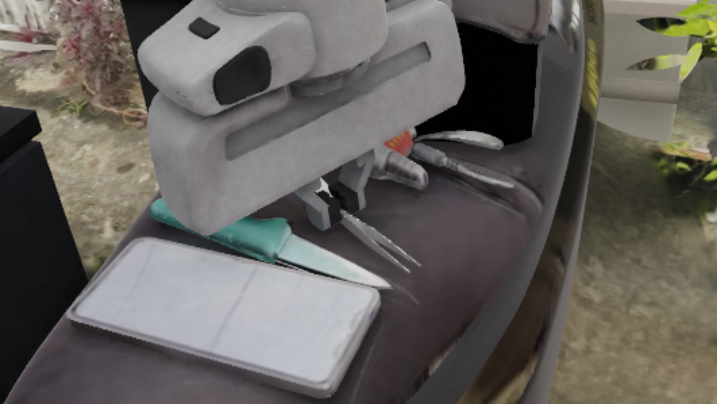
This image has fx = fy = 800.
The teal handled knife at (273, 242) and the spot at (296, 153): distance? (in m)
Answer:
0.066 m.
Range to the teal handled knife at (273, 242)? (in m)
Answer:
0.481 m.
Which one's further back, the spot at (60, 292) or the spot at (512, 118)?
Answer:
The spot at (60, 292).
